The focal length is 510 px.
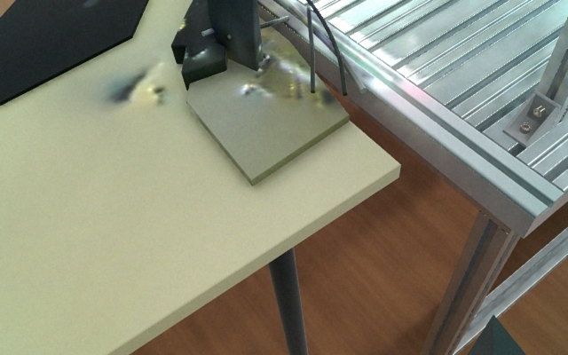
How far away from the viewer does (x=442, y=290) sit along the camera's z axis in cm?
119.4

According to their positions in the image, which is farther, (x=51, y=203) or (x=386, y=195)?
(x=386, y=195)

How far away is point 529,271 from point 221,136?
76.2 cm

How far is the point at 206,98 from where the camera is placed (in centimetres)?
58.8

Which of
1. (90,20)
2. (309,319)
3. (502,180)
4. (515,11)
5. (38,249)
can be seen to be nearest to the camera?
(502,180)

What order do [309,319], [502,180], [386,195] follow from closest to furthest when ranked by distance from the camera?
1. [502,180]
2. [309,319]
3. [386,195]

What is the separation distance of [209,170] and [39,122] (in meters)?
0.23

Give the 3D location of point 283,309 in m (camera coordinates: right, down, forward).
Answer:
(-0.001, 0.192, 0.742)

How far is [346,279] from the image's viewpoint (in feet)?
4.04

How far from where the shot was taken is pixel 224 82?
1.979ft

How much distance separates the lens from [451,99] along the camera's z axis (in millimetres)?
535

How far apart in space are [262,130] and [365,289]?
2.504 ft

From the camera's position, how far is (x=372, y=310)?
3.871 ft

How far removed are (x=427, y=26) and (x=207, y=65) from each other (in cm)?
26.7

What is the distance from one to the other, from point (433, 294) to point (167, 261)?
86.7 centimetres

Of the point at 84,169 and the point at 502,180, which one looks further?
the point at 84,169

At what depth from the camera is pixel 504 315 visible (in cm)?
114.7

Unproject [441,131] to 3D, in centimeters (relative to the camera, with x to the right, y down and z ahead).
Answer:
(15.8, -4.6, 51.0)

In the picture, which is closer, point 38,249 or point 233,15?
point 38,249

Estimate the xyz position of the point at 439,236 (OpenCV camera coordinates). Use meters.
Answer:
(0.391, 0.148, 1.279)

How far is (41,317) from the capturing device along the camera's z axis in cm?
45.8

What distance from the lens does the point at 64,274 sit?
0.48m

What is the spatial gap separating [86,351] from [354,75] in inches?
14.90
